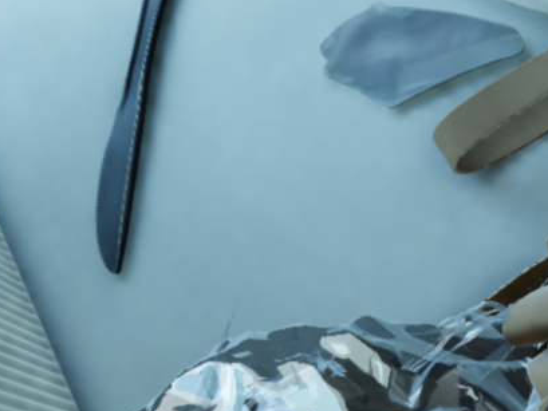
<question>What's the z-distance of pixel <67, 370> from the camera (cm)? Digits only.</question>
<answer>28</answer>
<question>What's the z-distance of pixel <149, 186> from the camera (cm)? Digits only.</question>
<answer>30</answer>
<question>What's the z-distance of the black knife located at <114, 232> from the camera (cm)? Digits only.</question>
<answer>29</answer>
